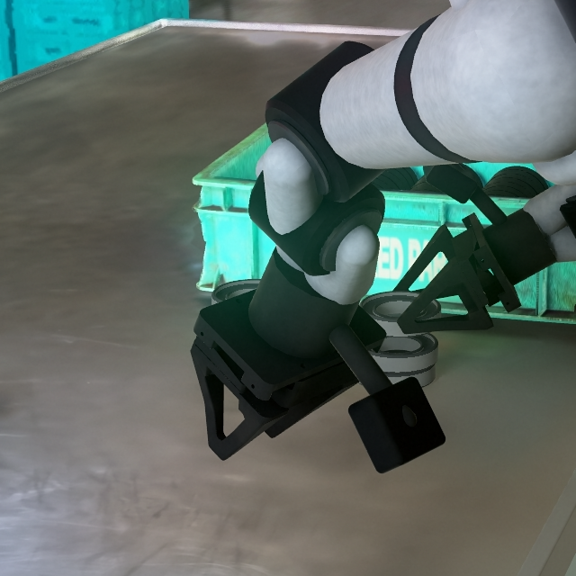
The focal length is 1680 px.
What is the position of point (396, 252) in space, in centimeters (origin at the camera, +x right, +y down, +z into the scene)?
(10.8, -3.5, 166.6)

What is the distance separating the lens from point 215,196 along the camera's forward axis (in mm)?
1706

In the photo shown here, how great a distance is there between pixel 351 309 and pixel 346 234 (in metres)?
0.081

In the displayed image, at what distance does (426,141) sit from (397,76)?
0.097 feet

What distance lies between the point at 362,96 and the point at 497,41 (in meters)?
0.137

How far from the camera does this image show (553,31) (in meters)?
0.603

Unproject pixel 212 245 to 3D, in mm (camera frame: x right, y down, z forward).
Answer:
(-77, -44, 1724)

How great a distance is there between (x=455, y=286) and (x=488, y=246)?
0.047 m

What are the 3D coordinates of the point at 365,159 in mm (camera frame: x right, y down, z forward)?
(36, -60, 780)

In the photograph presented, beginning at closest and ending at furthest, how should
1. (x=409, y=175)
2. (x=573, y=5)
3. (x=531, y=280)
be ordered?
(x=573, y=5) < (x=531, y=280) < (x=409, y=175)

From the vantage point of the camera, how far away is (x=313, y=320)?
3.052 ft

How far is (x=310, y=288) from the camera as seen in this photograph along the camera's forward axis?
0.923m

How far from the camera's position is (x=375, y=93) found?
71.9 centimetres

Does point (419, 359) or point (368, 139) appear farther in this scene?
point (419, 359)

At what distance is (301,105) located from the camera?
32.16 inches

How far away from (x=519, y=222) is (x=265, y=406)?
22.28 inches

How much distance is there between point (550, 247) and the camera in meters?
1.465

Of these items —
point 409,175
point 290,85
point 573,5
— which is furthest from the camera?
point 409,175

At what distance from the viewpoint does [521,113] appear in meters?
0.609

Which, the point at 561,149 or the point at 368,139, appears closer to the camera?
the point at 561,149

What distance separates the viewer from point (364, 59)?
75.9 centimetres

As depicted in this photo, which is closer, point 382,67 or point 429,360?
point 382,67

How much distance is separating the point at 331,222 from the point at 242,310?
125 millimetres
